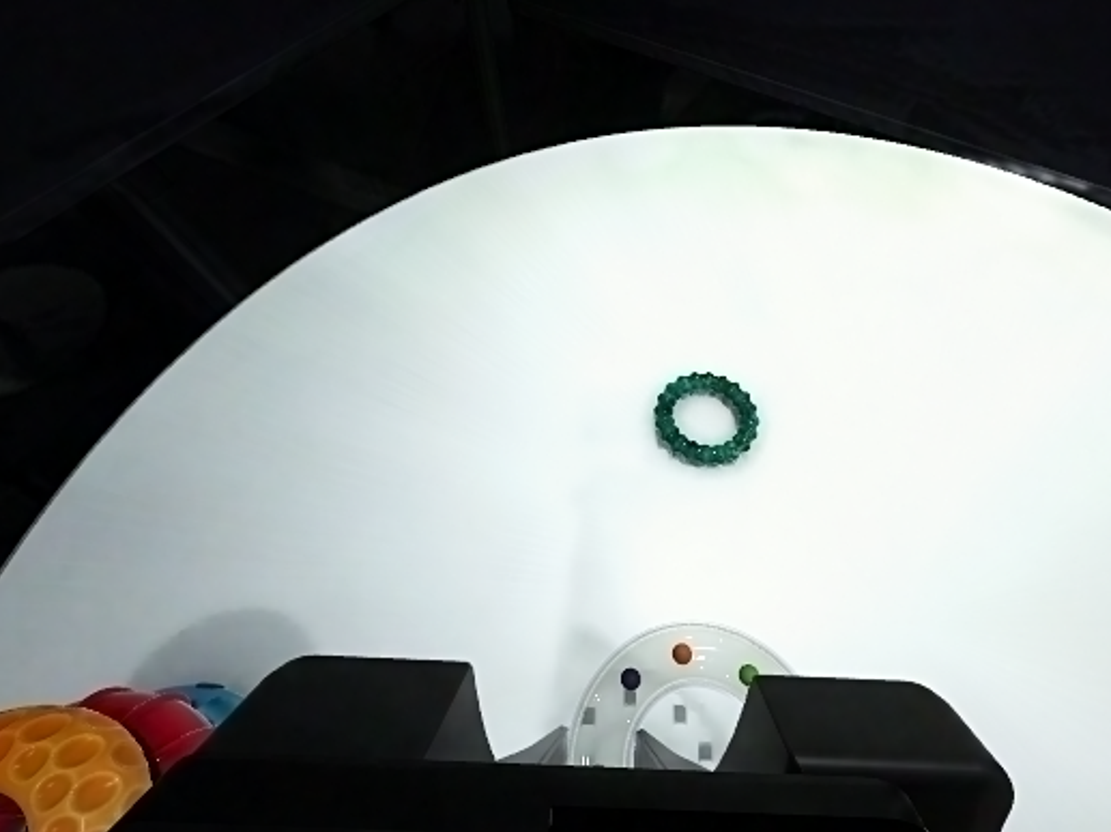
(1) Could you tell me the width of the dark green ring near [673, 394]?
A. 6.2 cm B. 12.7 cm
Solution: A.
